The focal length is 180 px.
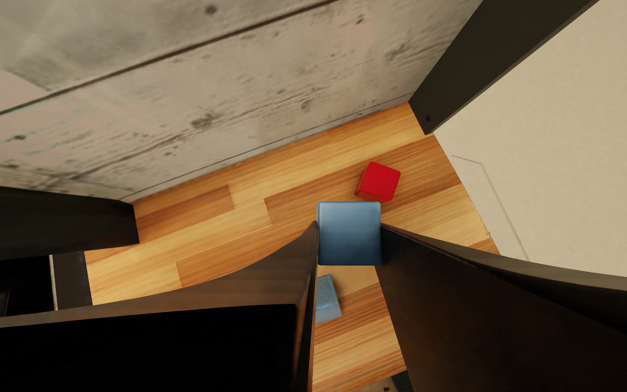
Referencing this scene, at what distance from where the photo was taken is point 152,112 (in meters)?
0.106

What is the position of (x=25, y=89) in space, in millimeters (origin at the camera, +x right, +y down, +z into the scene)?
(-117, -43, 75)

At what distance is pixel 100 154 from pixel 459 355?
0.200 metres

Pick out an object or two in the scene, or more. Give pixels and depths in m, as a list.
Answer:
- blue block (340, 228): 0.084 m
- red block (370, 181): 0.165 m

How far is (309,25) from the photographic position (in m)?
0.091

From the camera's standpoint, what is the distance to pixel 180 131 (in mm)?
127

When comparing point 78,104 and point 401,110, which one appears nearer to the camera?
point 78,104

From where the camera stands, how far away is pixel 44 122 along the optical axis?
0.293ft

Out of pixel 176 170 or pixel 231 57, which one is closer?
pixel 231 57

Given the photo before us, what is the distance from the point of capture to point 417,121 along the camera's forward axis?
0.670 ft

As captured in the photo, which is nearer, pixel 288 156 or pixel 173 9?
pixel 173 9

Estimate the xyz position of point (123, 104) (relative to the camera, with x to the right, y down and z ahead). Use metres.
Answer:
(-0.098, -0.047, 0.095)

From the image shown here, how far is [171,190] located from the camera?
0.198 metres

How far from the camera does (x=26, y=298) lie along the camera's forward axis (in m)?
0.240

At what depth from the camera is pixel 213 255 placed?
18.7 cm

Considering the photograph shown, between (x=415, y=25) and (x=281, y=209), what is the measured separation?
17.3cm

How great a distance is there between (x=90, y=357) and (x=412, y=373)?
84 mm

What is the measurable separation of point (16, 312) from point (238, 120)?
38.0 cm
